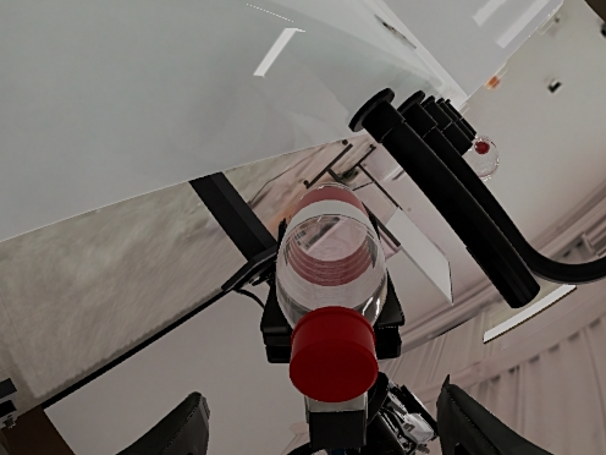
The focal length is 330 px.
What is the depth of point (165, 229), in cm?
170.1
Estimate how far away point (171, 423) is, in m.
0.067
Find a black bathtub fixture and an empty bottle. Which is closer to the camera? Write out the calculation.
Black bathtub fixture: pixel (385, 119), depth ≈ 23.1 cm
Empty bottle: pixel (334, 272), depth ≈ 13.8 cm
Comparison: 13.8 < 23.1
Answer: empty bottle
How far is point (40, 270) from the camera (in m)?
1.031
